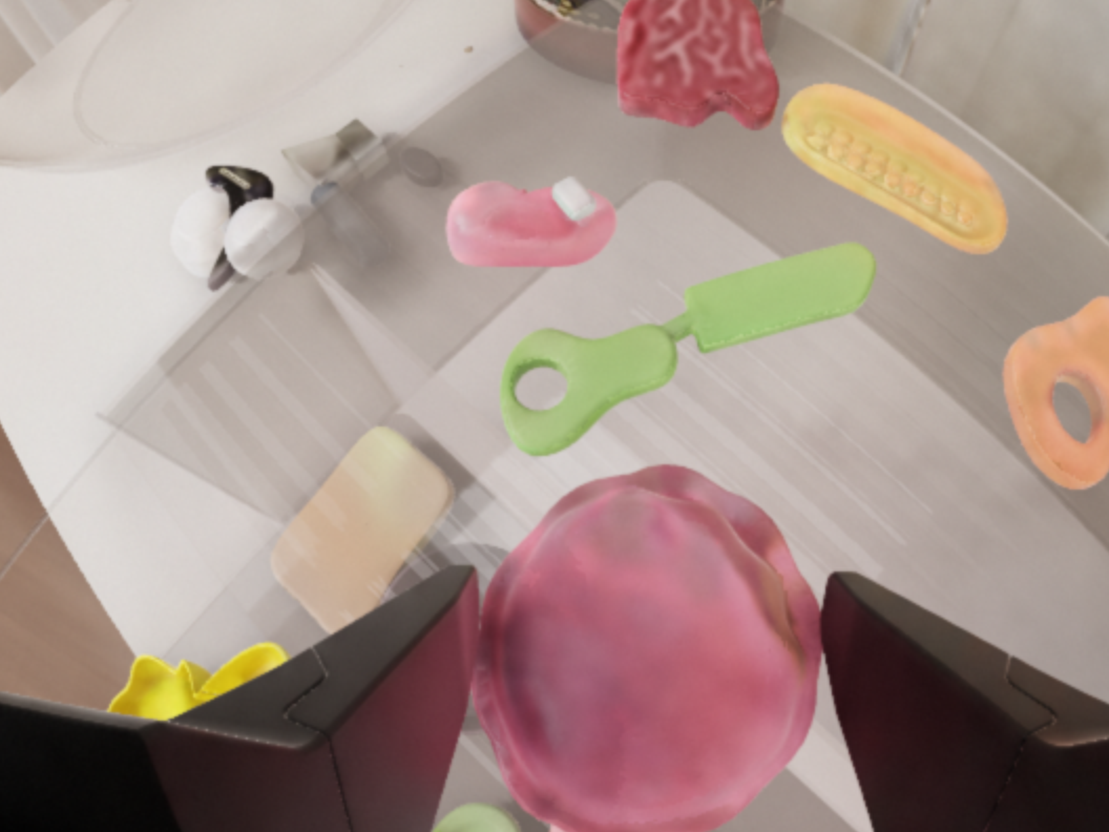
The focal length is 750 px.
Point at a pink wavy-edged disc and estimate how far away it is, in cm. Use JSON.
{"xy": [683, 587], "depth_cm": 10.0}
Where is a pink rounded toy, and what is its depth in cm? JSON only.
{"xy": [551, 236], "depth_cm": 16.6}
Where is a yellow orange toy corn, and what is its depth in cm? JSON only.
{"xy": [935, 200], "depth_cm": 16.8}
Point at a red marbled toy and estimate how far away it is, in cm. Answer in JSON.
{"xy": [677, 55], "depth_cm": 18.1}
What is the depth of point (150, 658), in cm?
25.8
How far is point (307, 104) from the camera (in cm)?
35.7
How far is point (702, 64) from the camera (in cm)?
18.0
